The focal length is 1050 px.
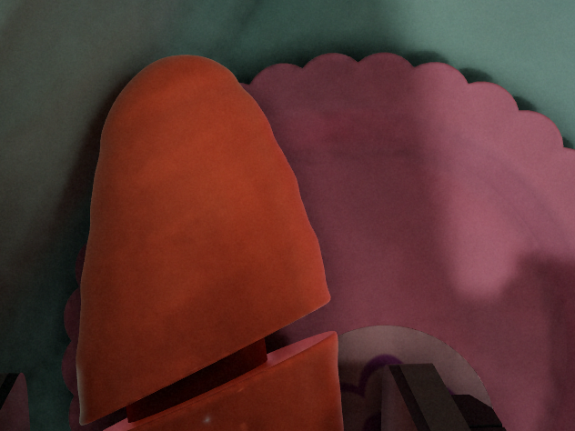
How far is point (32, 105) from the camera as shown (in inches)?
5.35

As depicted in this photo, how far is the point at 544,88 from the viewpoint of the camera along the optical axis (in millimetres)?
165

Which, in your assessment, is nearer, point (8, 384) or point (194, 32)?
point (8, 384)

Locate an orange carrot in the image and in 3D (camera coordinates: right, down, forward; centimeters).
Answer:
(237, 242), at (-0.6, 0.3, 13.4)

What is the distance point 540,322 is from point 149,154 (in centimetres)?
6.6

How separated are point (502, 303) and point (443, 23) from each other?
0.05m

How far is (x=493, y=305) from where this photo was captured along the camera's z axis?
0.532 feet

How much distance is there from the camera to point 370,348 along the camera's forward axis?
0.16 metres

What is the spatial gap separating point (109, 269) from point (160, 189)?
12mm

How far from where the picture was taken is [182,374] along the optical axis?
12.9cm

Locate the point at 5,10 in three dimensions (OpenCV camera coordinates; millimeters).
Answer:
(-32, -23, 119)

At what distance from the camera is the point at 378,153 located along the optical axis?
0.17 metres

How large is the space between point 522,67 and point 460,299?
3.8 centimetres

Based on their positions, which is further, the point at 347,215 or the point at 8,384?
the point at 347,215

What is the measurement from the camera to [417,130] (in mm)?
163

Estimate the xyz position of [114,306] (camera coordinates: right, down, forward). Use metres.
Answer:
(-0.022, 0.012, 0.135)

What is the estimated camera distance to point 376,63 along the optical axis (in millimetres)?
162
